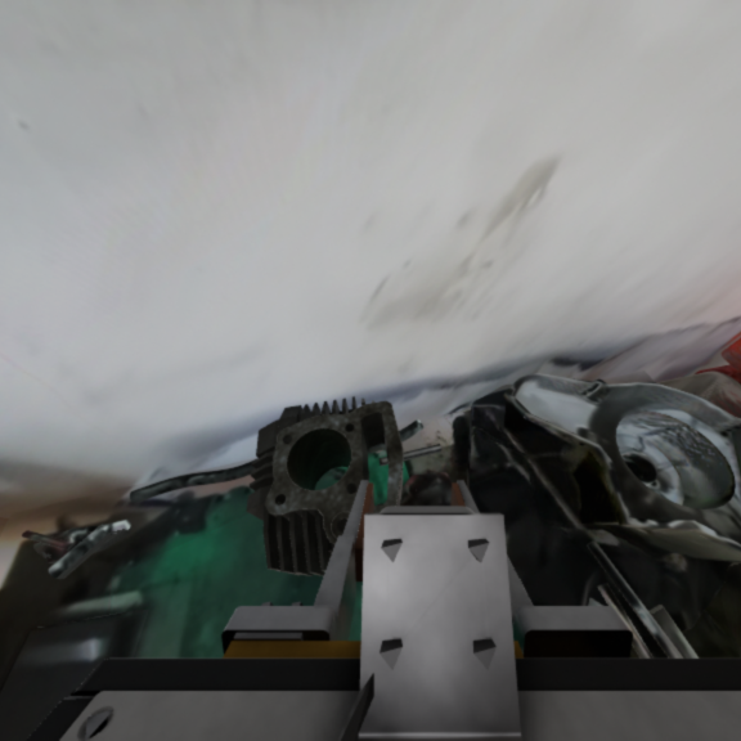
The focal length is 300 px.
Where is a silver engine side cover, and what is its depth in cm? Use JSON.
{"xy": [681, 462], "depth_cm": 27.9}
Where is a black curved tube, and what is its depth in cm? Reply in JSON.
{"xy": [156, 489], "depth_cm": 32.1}
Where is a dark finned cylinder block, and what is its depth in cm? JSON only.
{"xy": [290, 512], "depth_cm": 22.8}
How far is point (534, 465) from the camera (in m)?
0.30
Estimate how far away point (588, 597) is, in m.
0.24
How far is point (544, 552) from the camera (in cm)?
24.9
